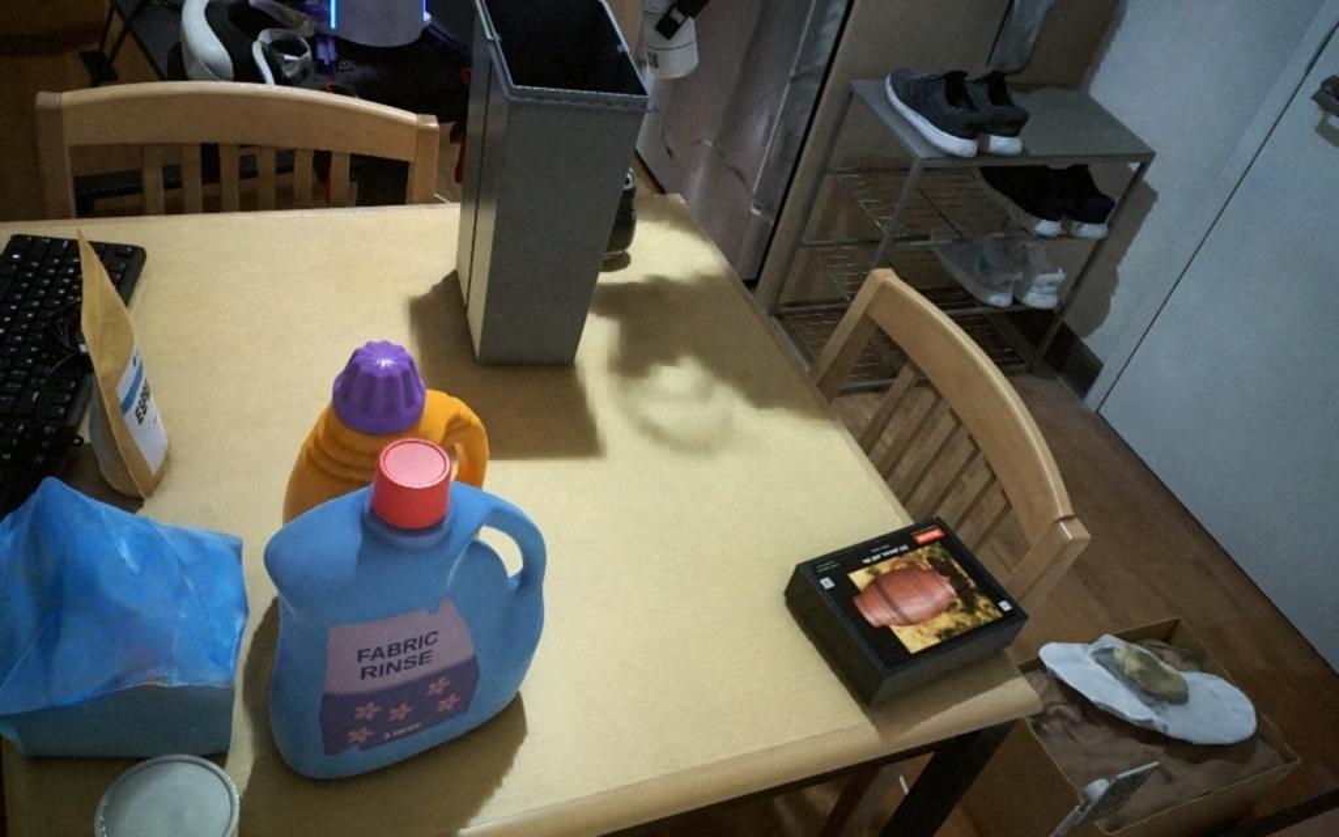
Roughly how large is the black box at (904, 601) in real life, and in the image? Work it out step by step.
Actual size ≈ 15.2 cm
Edge pixels: (876, 537), (936, 675)
Apparent size = √((936 − 876)² + (675 − 537)²) = 150 px
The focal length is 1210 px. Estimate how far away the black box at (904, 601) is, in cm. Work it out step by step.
Depth = focal length × actual size / apparent size = 1210 × 15.2 / 150 = 122.6 cm
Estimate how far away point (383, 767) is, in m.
0.993
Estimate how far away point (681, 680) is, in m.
1.125
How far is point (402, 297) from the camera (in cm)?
144.1
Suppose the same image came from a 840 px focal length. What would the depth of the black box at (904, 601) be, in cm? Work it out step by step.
Depth = focal length × actual size / apparent size = 840 × 15.2 / 150 = 85.1 cm
